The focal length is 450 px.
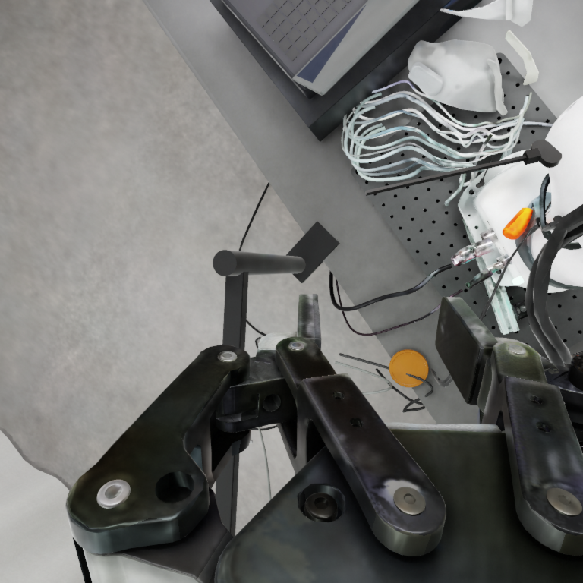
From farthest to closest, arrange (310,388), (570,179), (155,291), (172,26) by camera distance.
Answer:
(155,291), (172,26), (570,179), (310,388)

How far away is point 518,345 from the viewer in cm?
12.5

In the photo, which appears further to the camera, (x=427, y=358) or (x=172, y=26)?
(x=172, y=26)

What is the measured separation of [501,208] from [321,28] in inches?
15.03

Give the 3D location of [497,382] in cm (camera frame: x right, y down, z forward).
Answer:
(5.1, 2.3, 11.0)

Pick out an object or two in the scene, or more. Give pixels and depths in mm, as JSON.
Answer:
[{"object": "round orange lid", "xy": [407, 362], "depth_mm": 803}, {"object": "white shell", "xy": [462, 67], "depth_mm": 663}]

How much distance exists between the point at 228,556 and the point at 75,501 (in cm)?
2.8

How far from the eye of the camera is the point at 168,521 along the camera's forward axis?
7.2 centimetres

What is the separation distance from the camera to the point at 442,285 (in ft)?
2.532

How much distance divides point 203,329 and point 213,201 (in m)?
0.532

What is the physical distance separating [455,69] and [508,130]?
0.479ft

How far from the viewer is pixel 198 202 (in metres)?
1.860

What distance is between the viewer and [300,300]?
0.159 m

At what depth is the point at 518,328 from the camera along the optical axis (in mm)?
718

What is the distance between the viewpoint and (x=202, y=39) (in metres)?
0.880

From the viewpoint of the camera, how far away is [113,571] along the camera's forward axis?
2.94 inches

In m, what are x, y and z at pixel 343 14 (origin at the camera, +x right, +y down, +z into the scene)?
(0.078, -0.417, 0.673)
